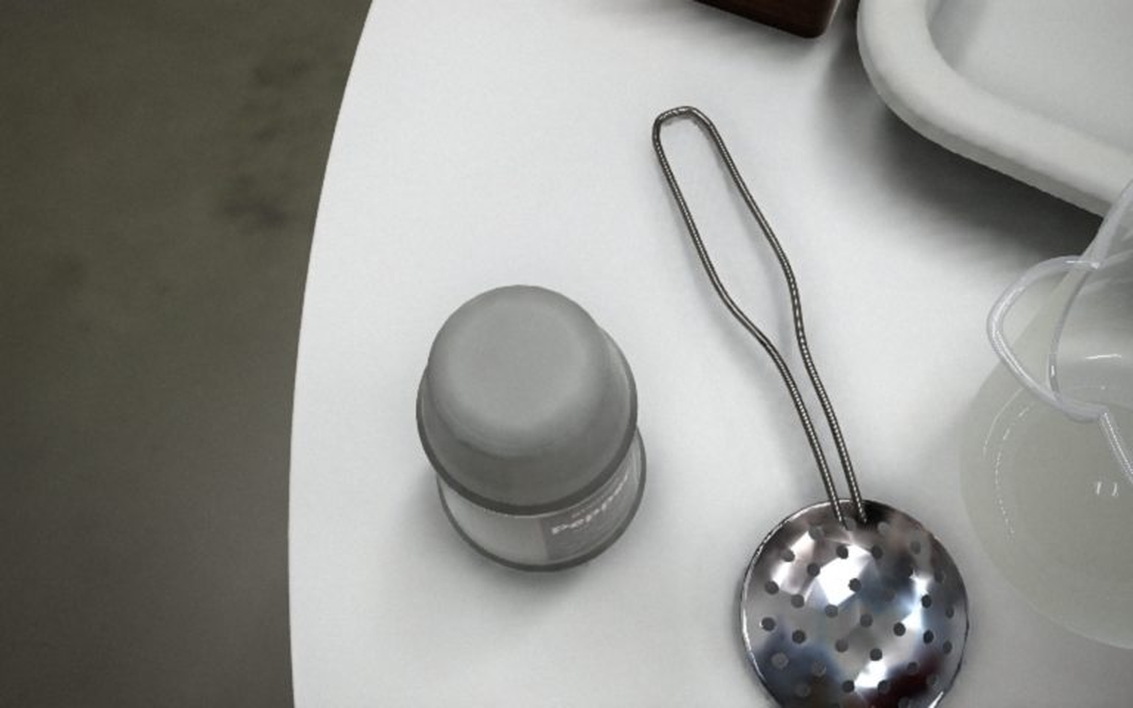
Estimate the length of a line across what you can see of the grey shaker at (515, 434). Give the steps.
Real span ≈ 3.7 cm
Edge pixels: (429, 462), (637, 395)
Span in the image = √((637 - 429)² + (462 - 395)²) = 219 px
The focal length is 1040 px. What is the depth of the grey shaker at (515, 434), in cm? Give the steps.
Distance from the camera = focal length · real span / span in the image = 1040 · 3.7 / 219 = 17.6 cm
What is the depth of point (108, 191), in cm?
108.7
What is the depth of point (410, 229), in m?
0.25
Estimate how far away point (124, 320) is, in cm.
103.8
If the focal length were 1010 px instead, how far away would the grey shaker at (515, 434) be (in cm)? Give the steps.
Distance from the camera = focal length · real span / span in the image = 1010 · 3.7 / 219 = 17.1 cm
